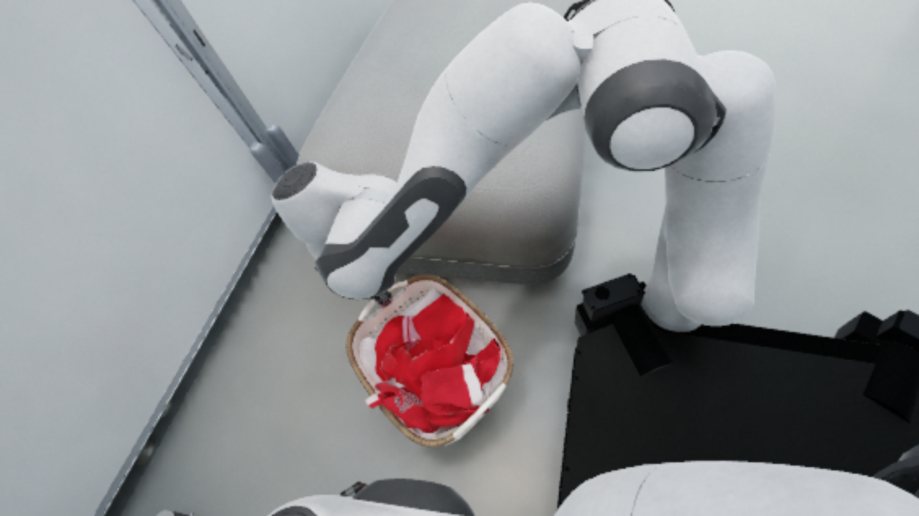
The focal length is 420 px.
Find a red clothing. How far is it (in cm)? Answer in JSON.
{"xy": [432, 341], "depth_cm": 75.7}
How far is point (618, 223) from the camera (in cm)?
107.3
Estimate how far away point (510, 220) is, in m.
0.77
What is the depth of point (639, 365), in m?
0.73
